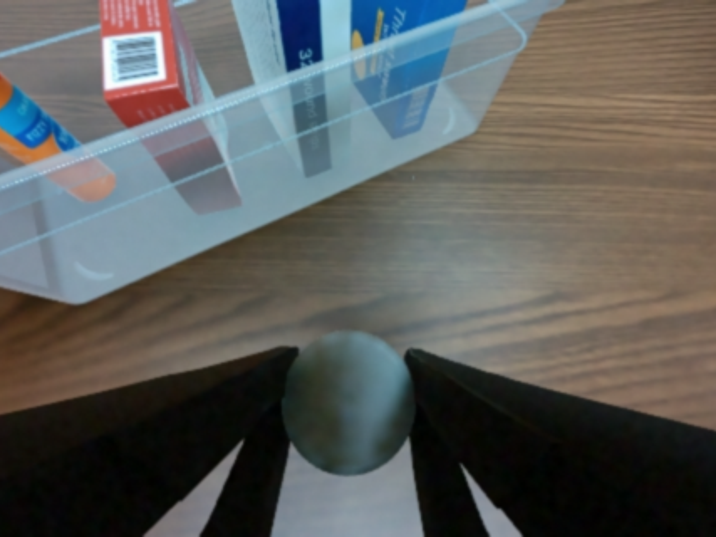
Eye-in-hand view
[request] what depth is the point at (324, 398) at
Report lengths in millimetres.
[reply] Estimated at 67mm.
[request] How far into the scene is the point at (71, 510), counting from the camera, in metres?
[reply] Close to 0.020m.
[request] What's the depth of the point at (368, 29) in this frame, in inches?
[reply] The camera is 7.6in from the point at (368, 29).
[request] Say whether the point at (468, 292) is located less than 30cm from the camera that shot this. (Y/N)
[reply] Y
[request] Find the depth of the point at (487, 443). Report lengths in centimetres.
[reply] About 3.2cm.
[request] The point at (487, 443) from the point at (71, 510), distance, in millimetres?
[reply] About 34mm apart.
